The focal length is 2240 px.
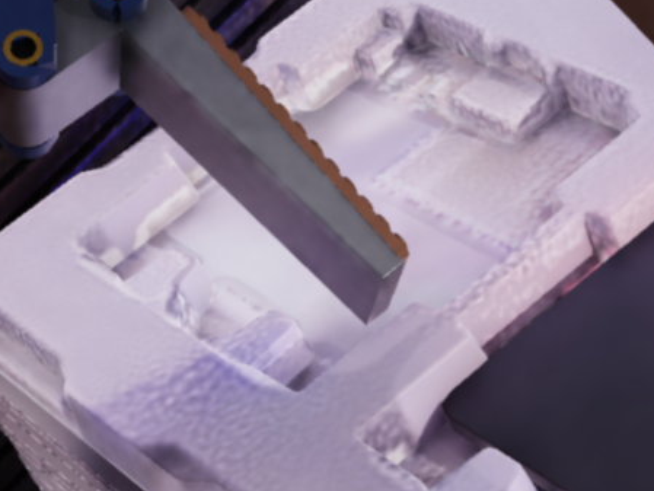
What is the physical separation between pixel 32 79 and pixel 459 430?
9.9 centimetres

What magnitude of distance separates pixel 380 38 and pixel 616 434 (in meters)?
0.141

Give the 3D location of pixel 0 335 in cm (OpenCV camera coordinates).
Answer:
(-6.5, 1.8, 44.5)

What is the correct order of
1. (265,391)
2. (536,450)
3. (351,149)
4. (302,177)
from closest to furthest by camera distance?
(302,177) < (536,450) < (265,391) < (351,149)

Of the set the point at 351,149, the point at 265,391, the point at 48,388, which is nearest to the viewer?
the point at 265,391

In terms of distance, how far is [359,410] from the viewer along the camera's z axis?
38.3 cm

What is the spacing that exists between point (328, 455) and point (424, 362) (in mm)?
24

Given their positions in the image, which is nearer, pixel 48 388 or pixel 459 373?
pixel 459 373

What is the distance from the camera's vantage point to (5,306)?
444mm

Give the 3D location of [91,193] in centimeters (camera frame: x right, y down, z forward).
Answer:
(-4.9, -1.1, 46.5)

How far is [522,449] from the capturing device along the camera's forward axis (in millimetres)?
371

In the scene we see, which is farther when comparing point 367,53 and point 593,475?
point 367,53

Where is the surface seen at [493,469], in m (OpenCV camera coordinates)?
(0.027, 0.036, 0.364)

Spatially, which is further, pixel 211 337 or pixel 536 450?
pixel 211 337

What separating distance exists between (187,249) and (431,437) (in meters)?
0.089

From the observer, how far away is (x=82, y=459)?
1.379 feet

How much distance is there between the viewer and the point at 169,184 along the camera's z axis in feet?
1.521

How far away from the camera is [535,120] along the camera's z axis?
1.458 ft

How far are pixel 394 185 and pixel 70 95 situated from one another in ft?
0.356

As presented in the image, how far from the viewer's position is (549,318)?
0.394 meters

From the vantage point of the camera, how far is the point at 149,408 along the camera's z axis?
404 mm

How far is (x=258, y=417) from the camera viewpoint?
1.283ft

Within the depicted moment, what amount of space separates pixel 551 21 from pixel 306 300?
0.078m
